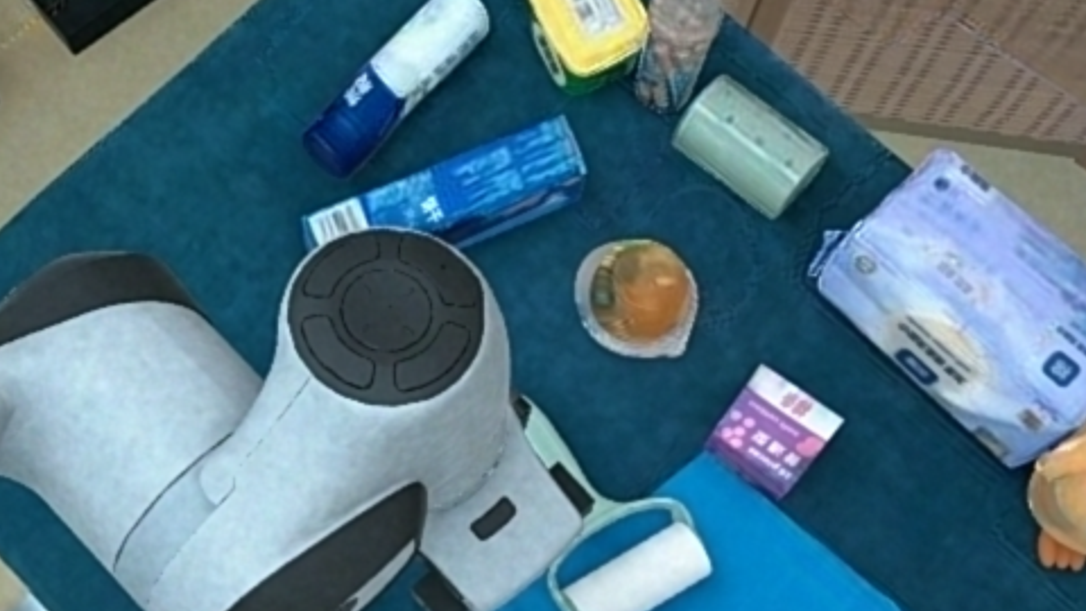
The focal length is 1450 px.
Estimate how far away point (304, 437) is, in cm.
50.5
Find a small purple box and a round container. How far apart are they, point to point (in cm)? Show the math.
Small purple box: pixel (765, 449), depth ≈ 102.7 cm
Round container: pixel (621, 297), depth ≈ 105.9 cm
Offset across the image ≈ 14.9 cm
Depth offset = 105.9 − 102.7 = 3.2 cm
Distance = √(offset across the image² + depth offset²) = √(14.9² + 3.2²) = 15.2 cm
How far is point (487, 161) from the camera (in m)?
1.086
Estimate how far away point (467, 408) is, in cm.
51.6
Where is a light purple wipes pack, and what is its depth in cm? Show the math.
Position in the image: (1010, 338)
Edge pixels: (918, 382), (1054, 235)
Size in pixels = √((1054 − 918)² + (382 − 235)²) = 200 px
Real size ≈ 13.6 cm
Distance from the camera = focal length × real size / size in pixels = 1450 × 13.6 / 200 = 98.6 cm
